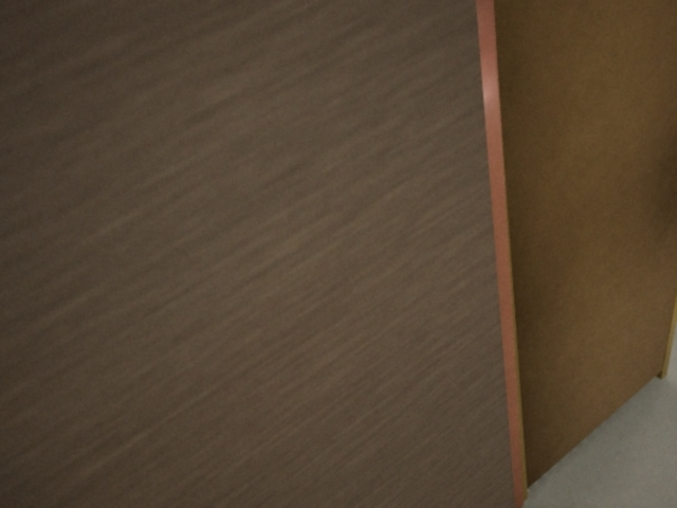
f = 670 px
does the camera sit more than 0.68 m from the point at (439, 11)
No
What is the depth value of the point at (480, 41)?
That's 0.405 m.
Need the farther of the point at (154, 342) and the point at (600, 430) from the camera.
That would be the point at (600, 430).
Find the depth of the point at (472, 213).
Around 0.476 m.
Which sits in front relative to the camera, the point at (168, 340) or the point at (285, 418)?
I'd say the point at (168, 340).
